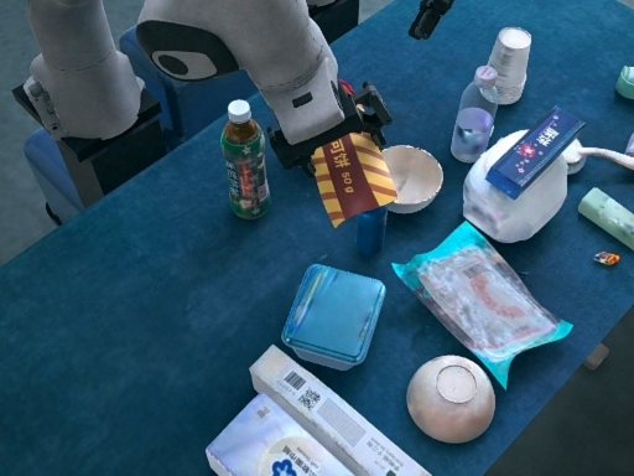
The camera is separated from the dark blue long box at <541, 148> by 1040 mm.
In this photo, of the spot at pixel <322, 278> and the paper cup at <513, 47>, the more distant one is the paper cup at <513, 47>.
The depth of the clear bottle at <477, 107> is 1127 mm.
From the viewpoint of this photo, the spot at pixel <290, 324> is 992 mm away.
